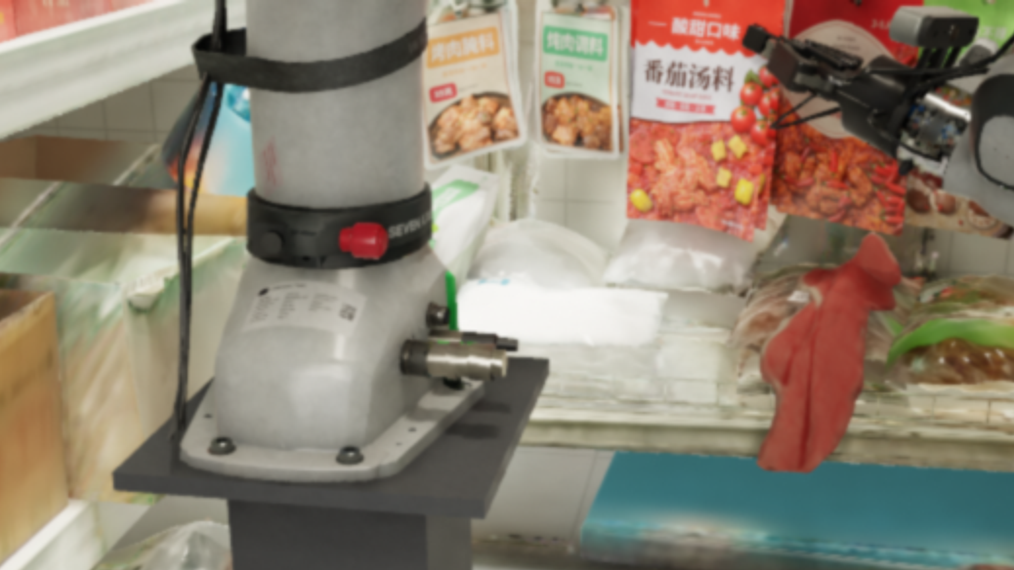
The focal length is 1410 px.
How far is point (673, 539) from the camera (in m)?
1.420
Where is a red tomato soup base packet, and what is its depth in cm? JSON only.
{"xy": [706, 162], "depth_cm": 136.4}
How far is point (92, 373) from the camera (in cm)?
111.8
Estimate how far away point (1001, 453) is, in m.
1.284
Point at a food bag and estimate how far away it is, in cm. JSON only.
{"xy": [1009, 334], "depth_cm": 135.8}
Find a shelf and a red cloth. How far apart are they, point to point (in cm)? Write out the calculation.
Shelf: at (581, 418), depth ≈ 134.7 cm
Red cloth: at (811, 381), depth ≈ 128.9 cm
Gap in the image plane ≈ 21.2 cm
Depth gap = 134.7 - 128.9 = 5.8 cm
Distance = √(gap in the image plane² + depth gap²) = √(21.2² + 5.8²) = 22.0 cm
